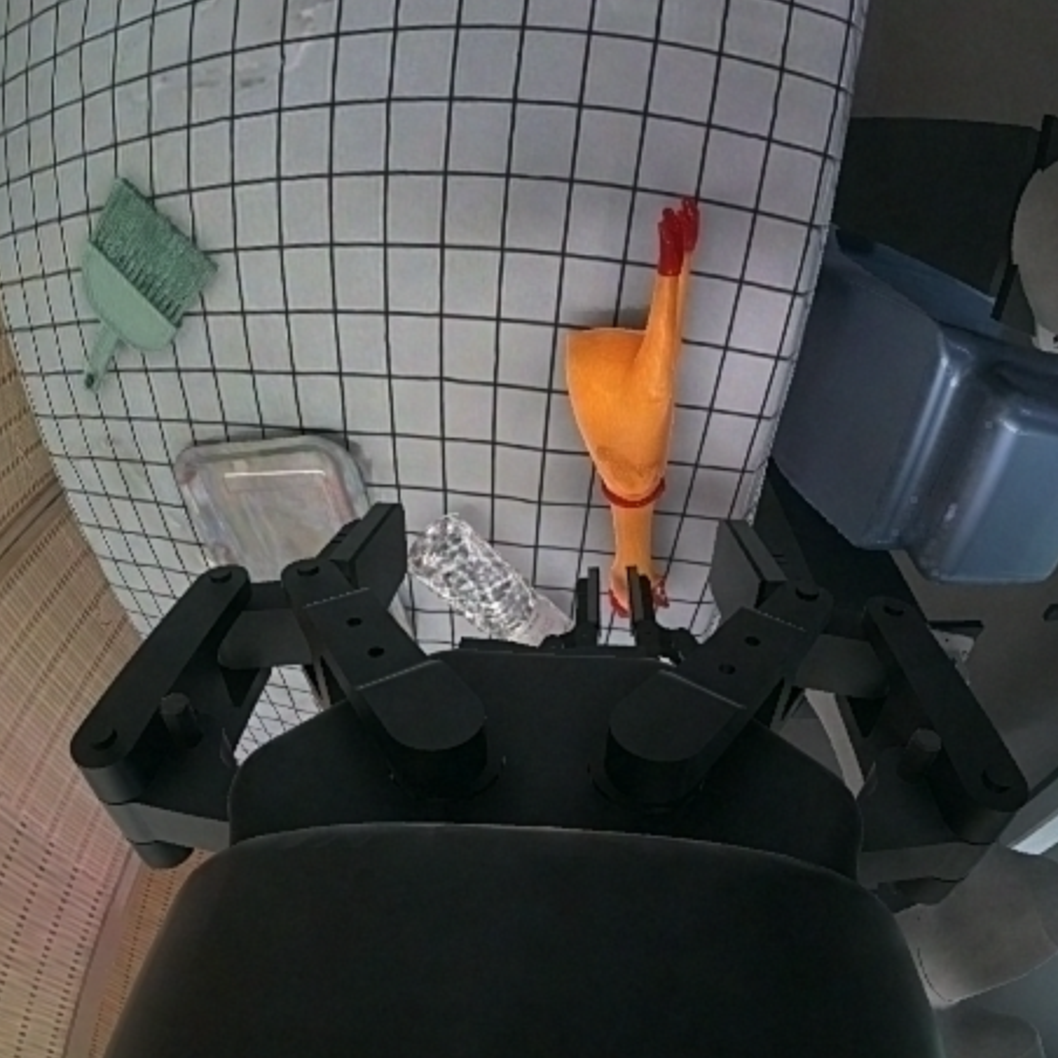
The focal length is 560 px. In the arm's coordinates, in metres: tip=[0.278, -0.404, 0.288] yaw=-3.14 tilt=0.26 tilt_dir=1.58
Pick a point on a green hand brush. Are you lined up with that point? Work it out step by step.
Green hand brush: pixel (150, 321)
Spot straight below the gripper: (573, 304)
Gap right in the image ≈ -0.323 m
Gap up in the image ≈ 0.004 m
Image right, in the arm's axes = (cos(yaw), sin(yaw)) = (cos(-3.14), sin(-3.14)) = (-1.000, -0.002)
Image up, in the arm's axes = (-sin(yaw), cos(yaw)) = (0.002, -1.000)
Move = gap right × image right + gap up × image up = -0.323 × (-1.000, -0.002) + 0.004 × (0.002, -1.000) = (0.323, -0.003) m
New position = tip + move = (0.278, -0.404) + (0.323, -0.003) = (0.601, -0.407) m
Length of the move = √(0.323² + (-0.003)²) = 0.323 m
Lined up (within 0.02 m)? 0.323 ≥ 0.02, so no
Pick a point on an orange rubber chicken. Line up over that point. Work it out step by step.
Orange rubber chicken: pixel (633, 445)
Spot straight below the gripper: (573, 304)
Gap right in the image ≈ 0.039 m
Gap up in the image ≈ -0.061 m
Image right, in the arm's axes = (cos(yaw), sin(yaw)) = (cos(-3.14), sin(-3.14)) = (-1.000, -0.002)
Image up, in the arm's axes = (-sin(yaw), cos(yaw)) = (0.002, -1.000)
Move = gap right × image right + gap up × image up = 0.039 × (-1.000, -0.002) + (-0.061) × (0.002, -1.000) = (-0.039, 0.061) m
New position = tip + move = (0.278, -0.404) + (-0.039, 0.061) = (0.239, -0.343) m
Length of the move = √((-0.039)² + 0.061²) = 0.072 m
Already lined up (within 0.02 m)? 0.072 ≥ 0.02, so no
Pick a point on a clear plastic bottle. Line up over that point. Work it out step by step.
Clear plastic bottle: pixel (471, 579)
Spot straight below the gripper: (573, 304)
Gap right in the image ≈ -0.066 m
Gap up in the image ≈ -0.193 m
Image right, in the arm's axes = (cos(yaw), sin(yaw)) = (cos(-3.14), sin(-3.14)) = (-1.000, -0.002)
Image up, in the arm's axes = (-sin(yaw), cos(yaw)) = (0.002, -1.000)
Move = gap right × image right + gap up × image up = -0.066 × (-1.000, -0.002) + (-0.193) × (0.002, -1.000) = (0.066, 0.193) m
New position = tip + move = (0.278, -0.404) + (0.066, 0.193) = (0.344, -0.211) m
Length of the move = √(0.066² + 0.193²) = 0.204 m
Already lined up (within 0.02 m)? 0.204 ≥ 0.02, so no
